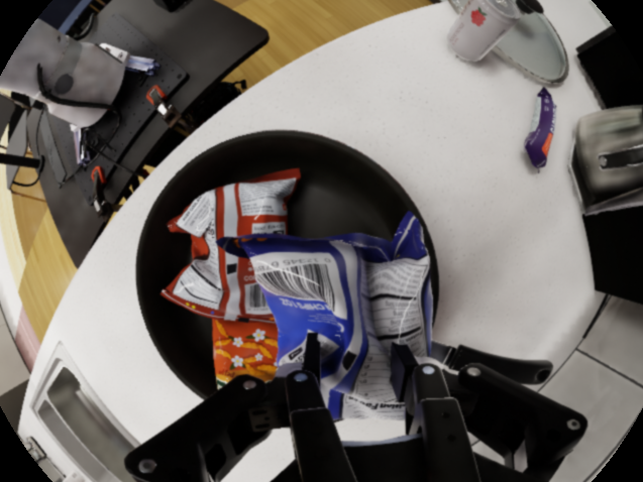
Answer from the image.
How far is the soda can seen at [473, 21] from where the picture was taken in cm?
15.9cm
If you measured from the camera, would the surface at [165, 35] or the purple snack bar seen at [535, 136] be closer?
the purple snack bar seen at [535, 136]
camera to the surface at [144, 385] distance pls
I need it in cm.
26.9cm
Please determine whether the surface at [172, 195] is closer to the camera than the surface at [208, 356]. Reply YES or NO.
YES
